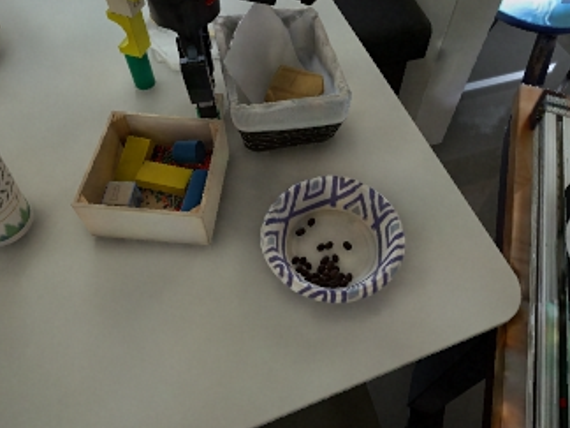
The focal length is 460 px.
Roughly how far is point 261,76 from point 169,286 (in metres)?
0.280

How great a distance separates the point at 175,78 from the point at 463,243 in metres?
0.449

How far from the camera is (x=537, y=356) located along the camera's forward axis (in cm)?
44.8

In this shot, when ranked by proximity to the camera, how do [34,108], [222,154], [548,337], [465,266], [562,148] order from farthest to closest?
[34,108]
[562,148]
[222,154]
[465,266]
[548,337]

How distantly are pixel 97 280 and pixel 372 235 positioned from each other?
0.298 meters

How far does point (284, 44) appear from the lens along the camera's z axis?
0.614 m

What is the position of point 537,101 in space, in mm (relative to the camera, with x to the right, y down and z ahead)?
(385, -172, 667)

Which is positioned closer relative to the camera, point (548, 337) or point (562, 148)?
point (548, 337)

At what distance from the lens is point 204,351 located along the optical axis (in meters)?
0.465

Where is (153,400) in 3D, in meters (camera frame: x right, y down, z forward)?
(-0.117, 0.168, 0.444)

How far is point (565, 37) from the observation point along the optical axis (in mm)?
1806

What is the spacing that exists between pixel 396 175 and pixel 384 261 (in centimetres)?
13.6

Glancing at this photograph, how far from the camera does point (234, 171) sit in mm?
576

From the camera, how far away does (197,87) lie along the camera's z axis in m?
0.503

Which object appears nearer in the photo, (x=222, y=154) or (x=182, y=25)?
(x=182, y=25)

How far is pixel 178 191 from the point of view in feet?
1.775

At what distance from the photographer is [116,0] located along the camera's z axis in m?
0.527
